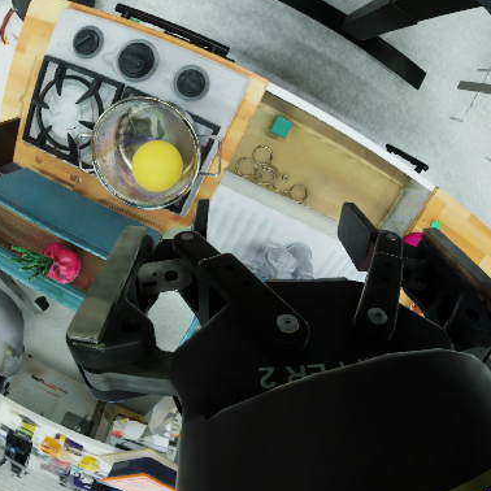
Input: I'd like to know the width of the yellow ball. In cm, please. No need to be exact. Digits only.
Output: 6
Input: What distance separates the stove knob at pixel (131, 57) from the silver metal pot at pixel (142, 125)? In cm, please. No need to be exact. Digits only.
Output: 9
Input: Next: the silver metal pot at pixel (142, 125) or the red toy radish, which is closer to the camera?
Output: red toy radish
